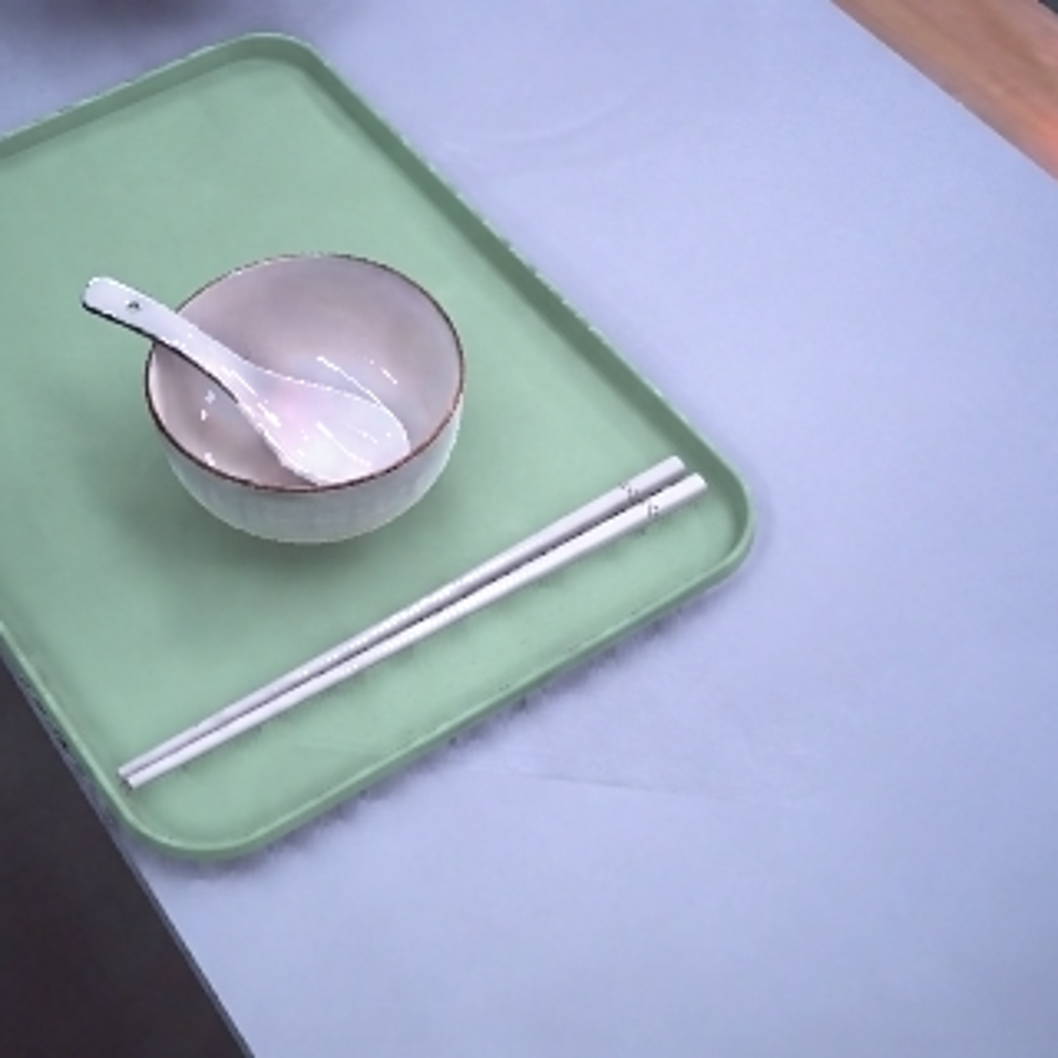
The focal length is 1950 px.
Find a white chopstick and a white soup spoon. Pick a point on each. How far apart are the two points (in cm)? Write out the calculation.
White chopstick: pixel (646, 477), depth ≈ 74.9 cm
White soup spoon: pixel (355, 431), depth ≈ 75.0 cm
Offset in the image plane ≈ 11.3 cm
Depth offset = 75.0 − 74.9 = 0.1 cm
Total distance = √(offset in the image plane² + depth offset²) = √(11.3² + 0.1²) = 11.3 cm
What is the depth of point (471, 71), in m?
0.919
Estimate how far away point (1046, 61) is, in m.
0.950
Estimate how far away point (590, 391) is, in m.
0.787
